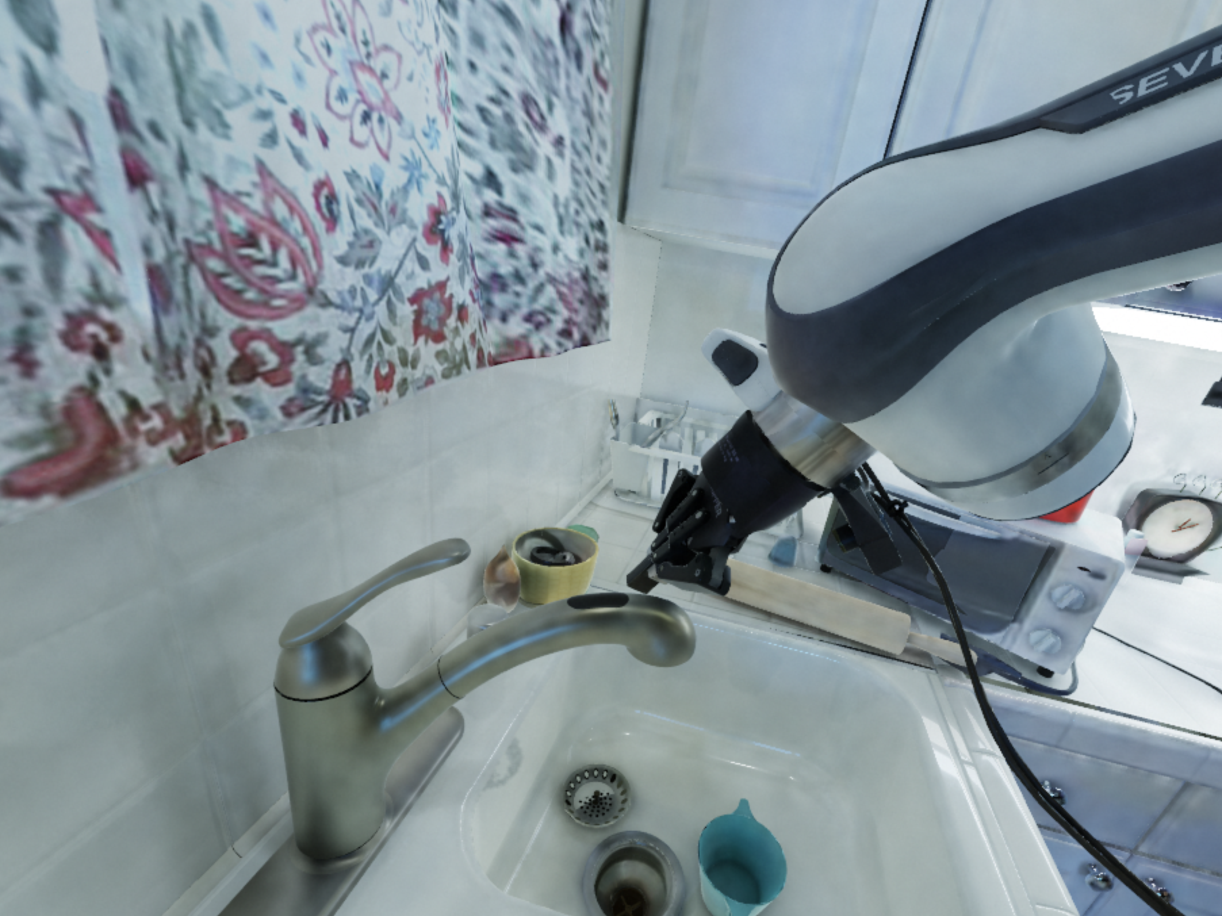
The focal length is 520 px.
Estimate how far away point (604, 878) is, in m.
0.610
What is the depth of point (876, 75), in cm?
71.4
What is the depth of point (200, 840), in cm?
33.4
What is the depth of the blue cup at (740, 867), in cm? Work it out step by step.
True size ≈ 10.0 cm
Opposite edges: (702, 897), (777, 841)
Size in the image = √((777 − 702)² + (897 − 841)²) = 94 px
Distance from the camera = focal length × true size ÷ size in the image = 520 × 10.0 ÷ 94 = 55.3 cm
